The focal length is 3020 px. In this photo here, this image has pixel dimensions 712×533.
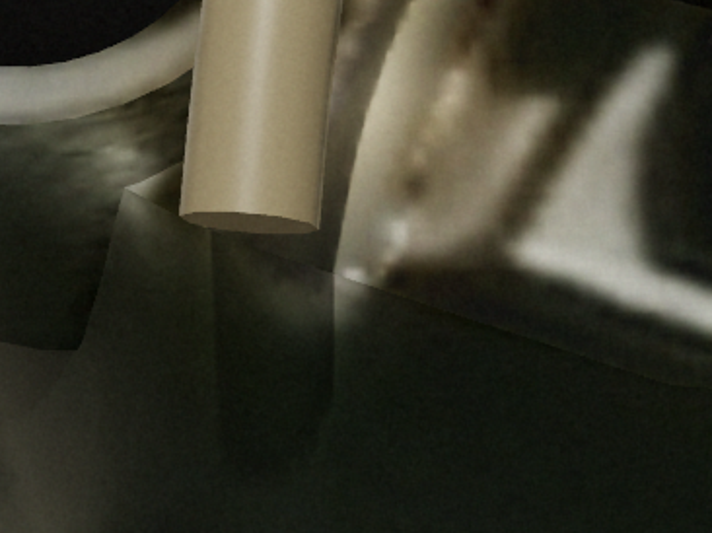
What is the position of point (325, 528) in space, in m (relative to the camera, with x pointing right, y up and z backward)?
(-0.003, -0.029, -0.333)

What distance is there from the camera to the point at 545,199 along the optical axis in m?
0.320

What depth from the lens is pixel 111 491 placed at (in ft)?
1.151

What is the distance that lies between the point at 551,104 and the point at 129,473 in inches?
2.58

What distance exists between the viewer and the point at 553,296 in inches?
12.29

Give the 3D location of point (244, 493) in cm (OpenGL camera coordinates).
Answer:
(-1.2, -2.5, -33.7)

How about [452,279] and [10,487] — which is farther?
[10,487]

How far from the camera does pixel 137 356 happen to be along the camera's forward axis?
33.5 cm

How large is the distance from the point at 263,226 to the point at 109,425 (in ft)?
0.172

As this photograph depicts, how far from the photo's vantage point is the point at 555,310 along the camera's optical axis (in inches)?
12.25

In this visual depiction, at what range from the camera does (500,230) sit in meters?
0.317

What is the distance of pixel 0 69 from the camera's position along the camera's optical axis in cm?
31.7

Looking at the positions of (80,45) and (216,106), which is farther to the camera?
(80,45)

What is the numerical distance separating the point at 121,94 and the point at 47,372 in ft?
0.161

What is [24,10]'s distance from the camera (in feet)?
1.112

